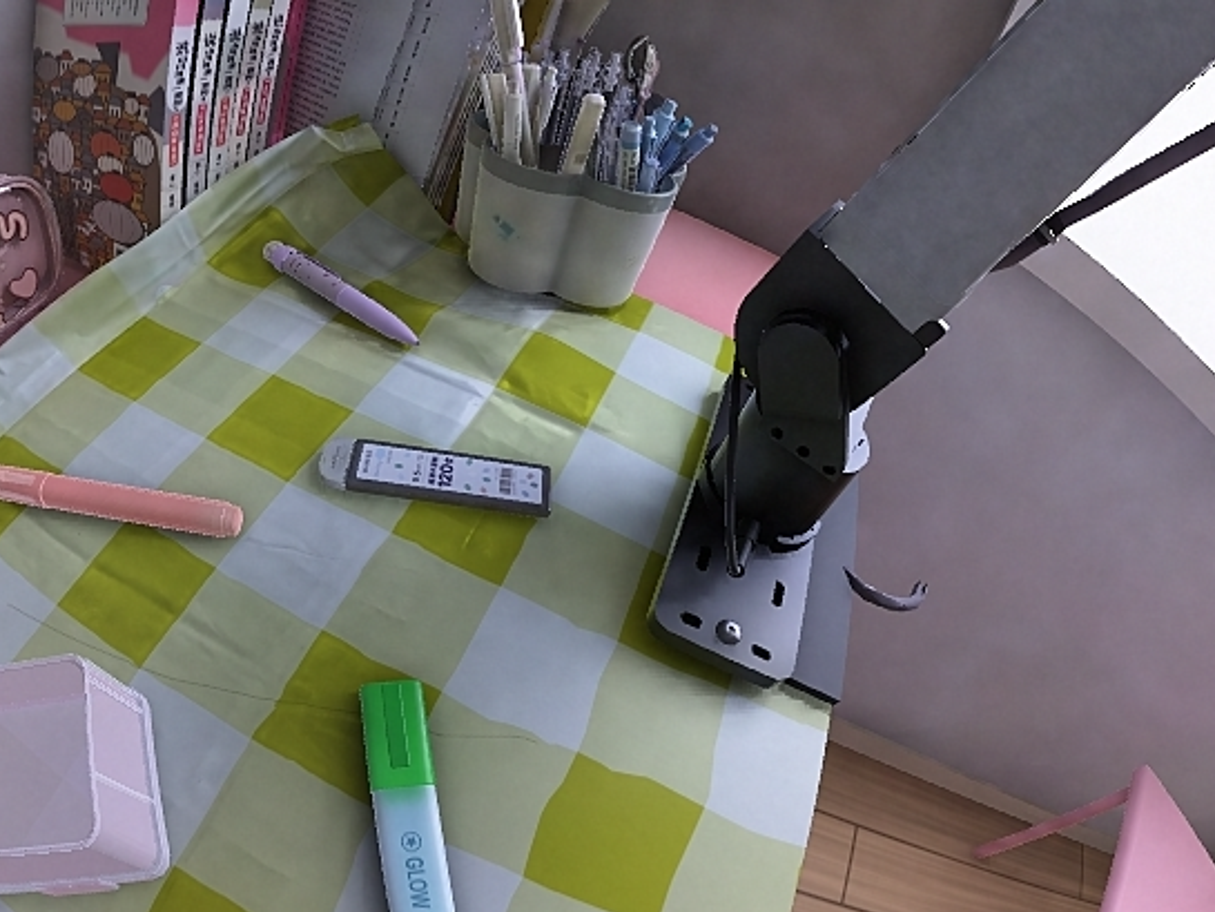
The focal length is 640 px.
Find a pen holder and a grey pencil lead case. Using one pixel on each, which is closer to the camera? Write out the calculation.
Pen holder: pixel (502, 221), depth ≈ 35.4 cm
Grey pencil lead case: pixel (478, 491), depth ≈ 29.4 cm
Comparison: 29.4 < 35.4
Answer: grey pencil lead case
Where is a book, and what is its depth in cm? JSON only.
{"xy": [261, 110], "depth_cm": 31.7}
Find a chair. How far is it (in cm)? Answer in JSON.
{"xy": [1164, 864], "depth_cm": 57.1}
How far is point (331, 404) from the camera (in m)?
0.31
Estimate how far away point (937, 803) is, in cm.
107.0
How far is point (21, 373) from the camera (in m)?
0.26
